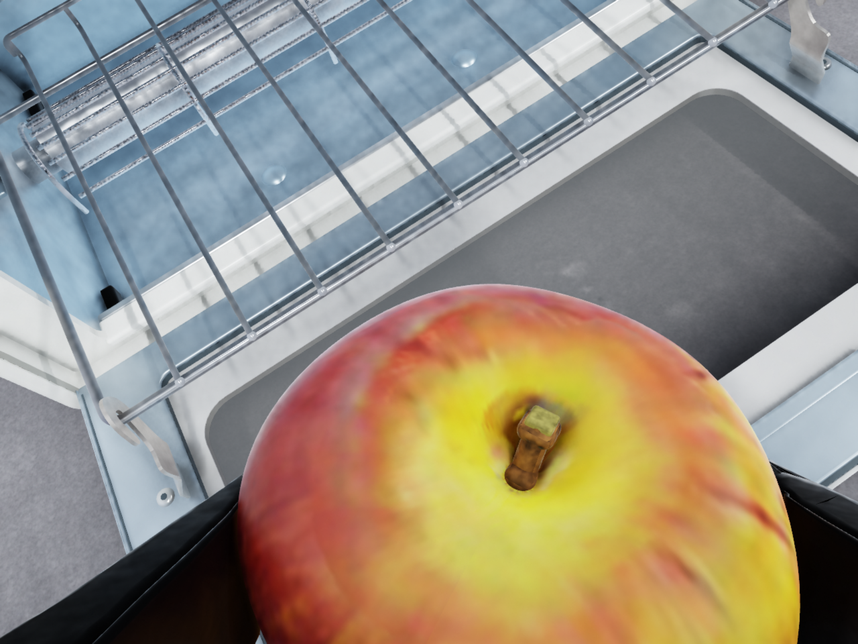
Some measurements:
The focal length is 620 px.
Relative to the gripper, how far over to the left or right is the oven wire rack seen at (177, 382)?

left: 7.9 centimeters

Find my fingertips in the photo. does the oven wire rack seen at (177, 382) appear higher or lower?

higher

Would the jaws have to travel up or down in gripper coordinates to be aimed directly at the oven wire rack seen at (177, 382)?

down

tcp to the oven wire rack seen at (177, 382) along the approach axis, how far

about 7.0 centimeters

